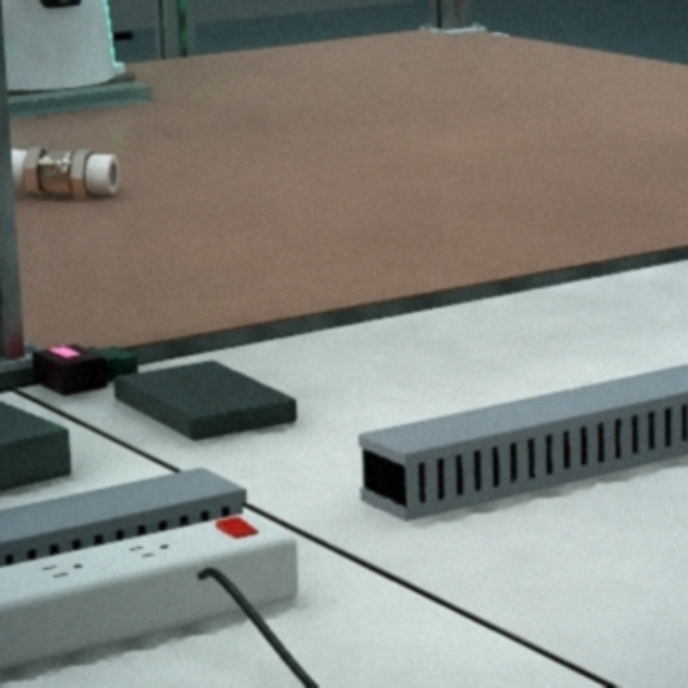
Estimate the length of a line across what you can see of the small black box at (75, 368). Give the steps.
Physical size: about 7.0 cm
Edge pixels: (34, 375), (137, 358)
Size in the image = sqrt((137 - 34)^2 + (375 - 358)^2) = 104 px
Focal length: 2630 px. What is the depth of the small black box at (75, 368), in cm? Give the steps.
Distance from the camera = focal length * physical size / size in the image = 2630 * 7.0 / 104 = 177.0 cm
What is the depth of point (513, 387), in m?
1.738
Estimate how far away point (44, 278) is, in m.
2.033
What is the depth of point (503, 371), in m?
1.776
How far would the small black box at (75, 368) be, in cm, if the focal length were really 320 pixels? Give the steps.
Distance from the camera = focal length * physical size / size in the image = 320 * 7.0 / 104 = 21.5 cm
